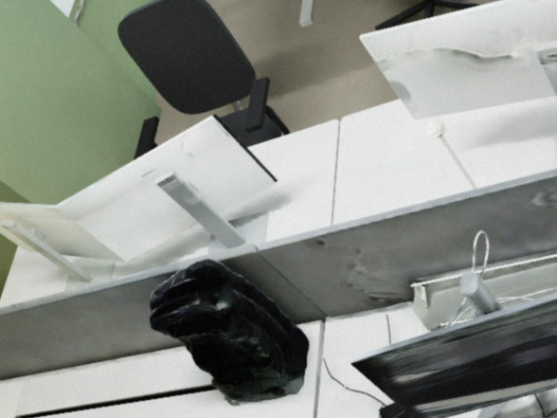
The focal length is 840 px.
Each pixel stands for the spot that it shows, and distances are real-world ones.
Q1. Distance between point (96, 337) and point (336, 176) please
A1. I'd say 0.97 m.

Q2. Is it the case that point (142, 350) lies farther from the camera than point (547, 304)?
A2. yes

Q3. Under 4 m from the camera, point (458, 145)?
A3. yes

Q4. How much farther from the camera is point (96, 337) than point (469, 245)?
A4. 0.68 m.

